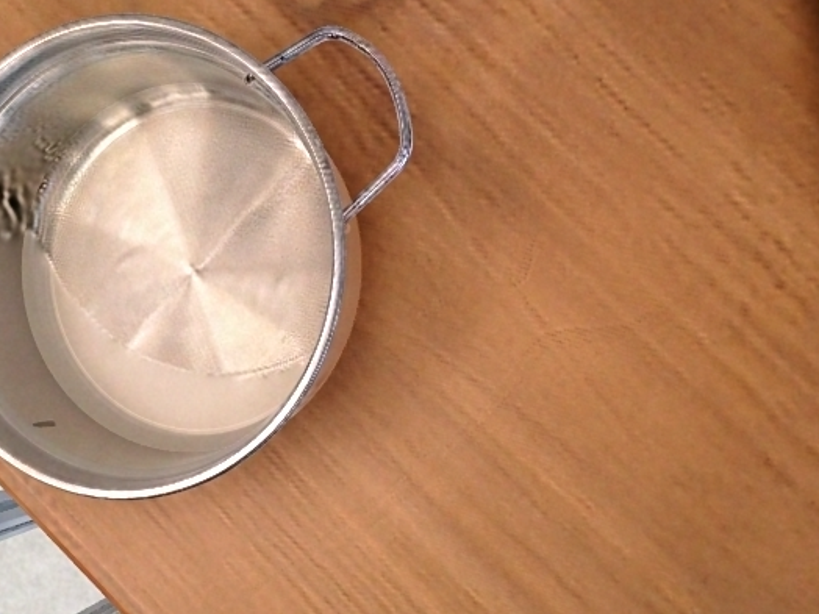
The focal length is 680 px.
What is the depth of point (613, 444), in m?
0.154
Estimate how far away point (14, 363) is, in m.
0.162
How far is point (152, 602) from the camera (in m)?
0.173
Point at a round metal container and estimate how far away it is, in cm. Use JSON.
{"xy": [210, 255], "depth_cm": 16.8}
